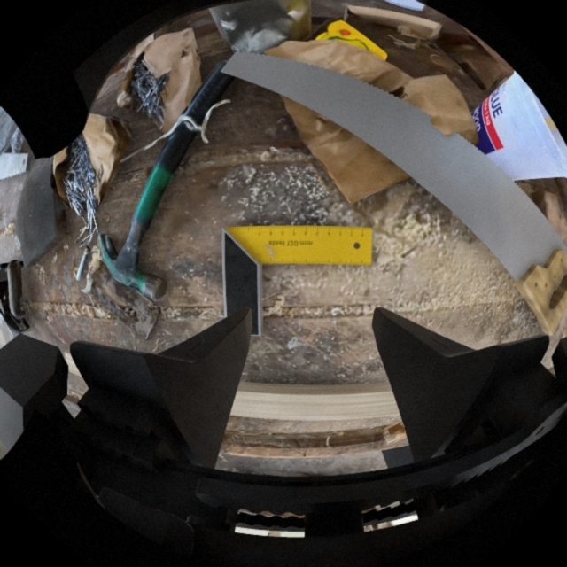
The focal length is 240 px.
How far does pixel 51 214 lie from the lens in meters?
0.193

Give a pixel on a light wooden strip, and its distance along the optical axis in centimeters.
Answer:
(371, 405), 20.6 centimeters

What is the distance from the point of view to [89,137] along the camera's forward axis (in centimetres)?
14.7

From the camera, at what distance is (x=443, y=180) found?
0.509ft

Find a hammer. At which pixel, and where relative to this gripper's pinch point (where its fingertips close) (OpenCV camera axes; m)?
(147, 209), offset (-0.145, -0.088, 0.080)

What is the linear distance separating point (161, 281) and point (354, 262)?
0.180 meters

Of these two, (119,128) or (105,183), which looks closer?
(119,128)

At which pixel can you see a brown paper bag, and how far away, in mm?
(100, 165), 175 mm

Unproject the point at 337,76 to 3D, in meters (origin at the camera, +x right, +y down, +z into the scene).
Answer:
(0.045, -0.169, 0.136)

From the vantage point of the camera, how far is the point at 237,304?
0.205 metres

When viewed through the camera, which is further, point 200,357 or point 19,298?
point 19,298

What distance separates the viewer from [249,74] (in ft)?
0.458

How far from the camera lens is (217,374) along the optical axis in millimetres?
71

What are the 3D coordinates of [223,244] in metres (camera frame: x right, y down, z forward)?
(-0.052, -0.034, 0.198)

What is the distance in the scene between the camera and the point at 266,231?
0.201 meters

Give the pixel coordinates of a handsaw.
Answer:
[491, 219]

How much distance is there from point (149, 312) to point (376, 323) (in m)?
0.219

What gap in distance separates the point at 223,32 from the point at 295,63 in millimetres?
107

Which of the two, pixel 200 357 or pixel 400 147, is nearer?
pixel 200 357

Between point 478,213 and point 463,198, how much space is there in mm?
24

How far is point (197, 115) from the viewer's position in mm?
172
